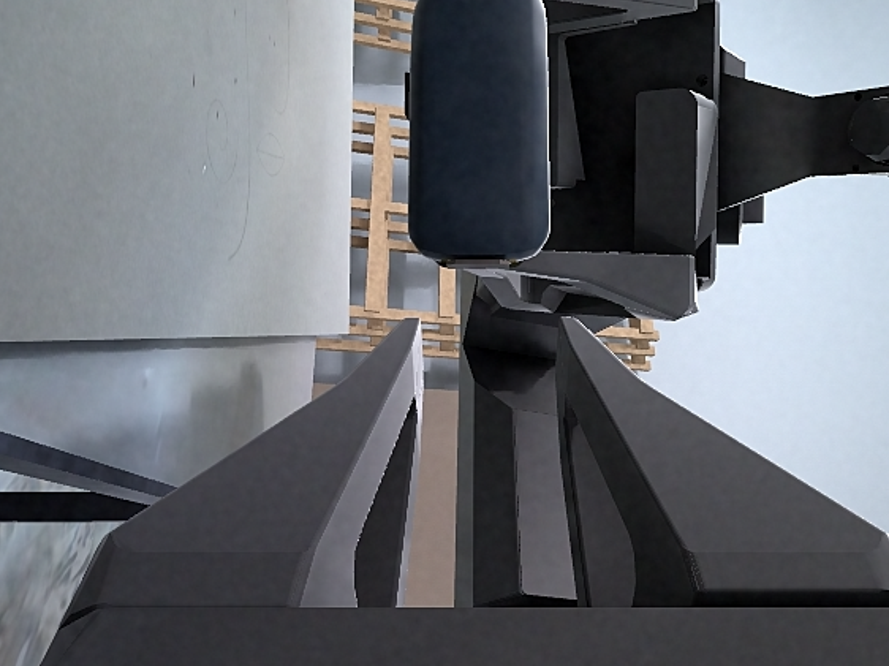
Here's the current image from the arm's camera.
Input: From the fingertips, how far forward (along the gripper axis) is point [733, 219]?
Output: 15 centimeters.
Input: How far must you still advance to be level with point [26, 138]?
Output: 18 centimeters.
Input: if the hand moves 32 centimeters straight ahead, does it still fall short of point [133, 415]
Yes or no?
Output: No.
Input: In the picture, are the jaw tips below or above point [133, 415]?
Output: Above.
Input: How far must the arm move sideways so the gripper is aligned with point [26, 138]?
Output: Left 18 centimeters.
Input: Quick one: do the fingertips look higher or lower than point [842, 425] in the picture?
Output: Higher.
